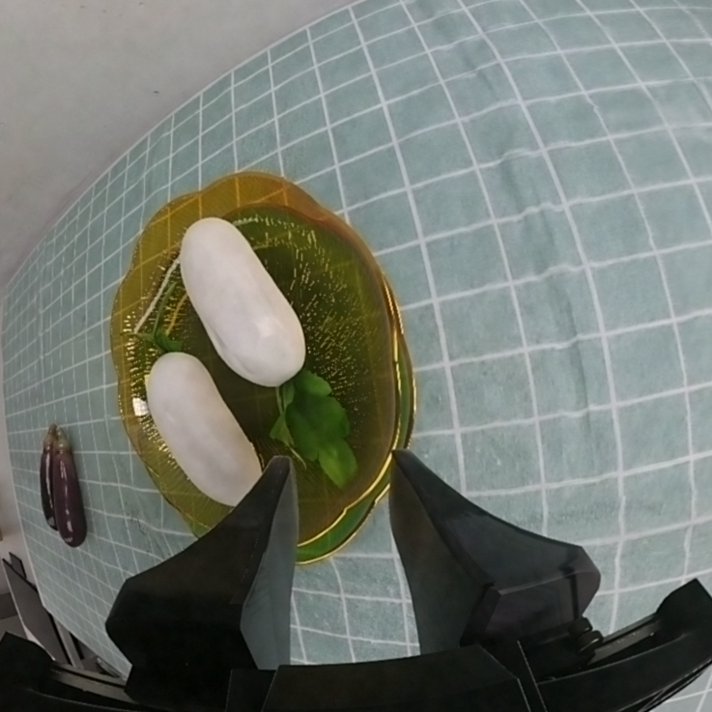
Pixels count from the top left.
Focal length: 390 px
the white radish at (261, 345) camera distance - 204 millimetres.
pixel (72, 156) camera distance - 380 millimetres.
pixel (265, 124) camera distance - 295 millimetres.
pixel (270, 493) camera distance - 87 millimetres.
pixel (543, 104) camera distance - 197 millimetres.
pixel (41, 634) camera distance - 671 millimetres.
